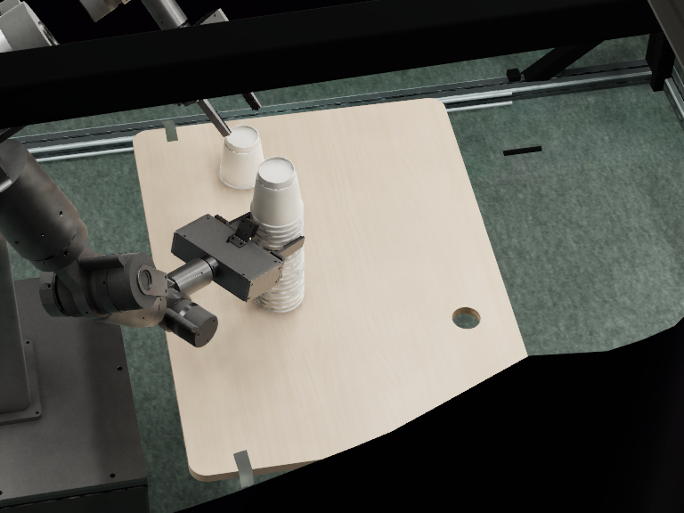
The range from the camera to the paper cup at [277, 211] is 3.12 m.
The range from the camera to pixel [459, 367] is 3.24 m.
The range from the camera to pixel [408, 416] is 3.17 m.
The range from the camera to pixel [98, 274] is 2.62 m.
The range from the camera to pixel [197, 232] is 3.12 m.
The range from the camera to pixel [195, 111] is 4.70 m.
The direct distance between pixel [98, 274] and the paper cup at [277, 211] works out to 0.55 m.
The distance from the camera to pixel [597, 95] minus the distance to pixel [98, 9] comes out to 1.55 m.
